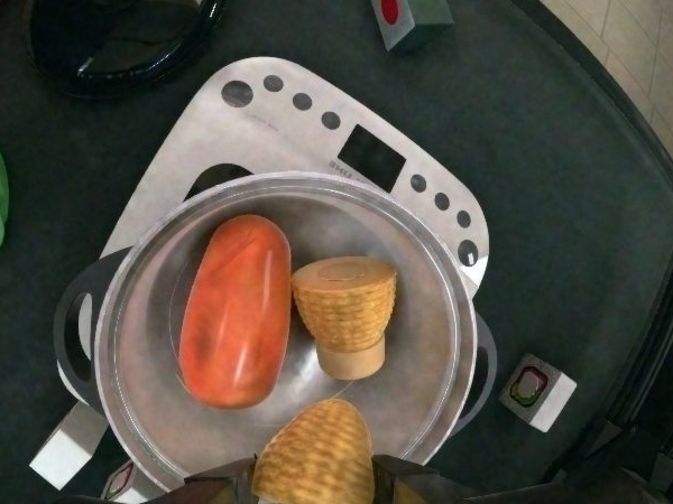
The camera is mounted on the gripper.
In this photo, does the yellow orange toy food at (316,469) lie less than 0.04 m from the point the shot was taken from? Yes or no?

no

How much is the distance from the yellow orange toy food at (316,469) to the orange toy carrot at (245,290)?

0.057 m

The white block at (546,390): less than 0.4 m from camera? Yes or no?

yes

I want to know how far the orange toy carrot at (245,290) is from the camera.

0.117 m

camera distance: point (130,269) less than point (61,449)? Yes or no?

yes

